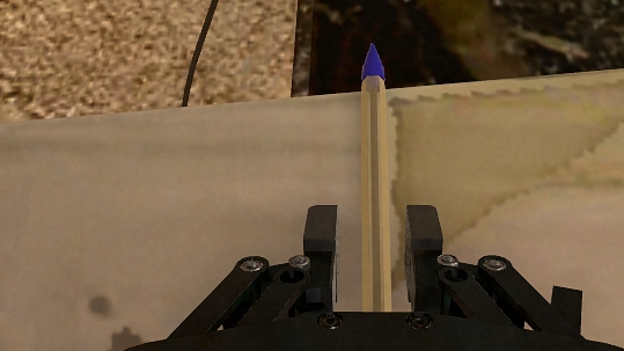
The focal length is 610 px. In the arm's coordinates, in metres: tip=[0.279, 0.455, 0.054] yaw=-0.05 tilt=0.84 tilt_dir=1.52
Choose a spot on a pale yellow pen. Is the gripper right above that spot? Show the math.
Pale yellow pen: at (376, 176)
Spot straight below the gripper: (371, 244)
Gap right in the image: about 0.002 m
Gap up in the image: about 0.021 m
Image right, in the arm's axes = (cos(yaw), sin(yaw)) = (cos(-0.05), sin(-0.05)) = (0.999, -0.050)
Image up, in the arm's axes = (-sin(yaw), cos(yaw)) = (0.050, 0.999)
Move = gap right * image right + gap up * image up = 0.002 * (0.999, -0.050) + 0.021 * (0.050, 0.999) = (0.003, 0.021) m
Target = tip + move = (0.279, 0.455) + (0.003, 0.021) = (0.282, 0.476) m
Distance to move = sqrt(0.003^2 + 0.021^2) = 0.021 m
Lined up (within 0.02 m)? 0.021 >= 0.02, so no
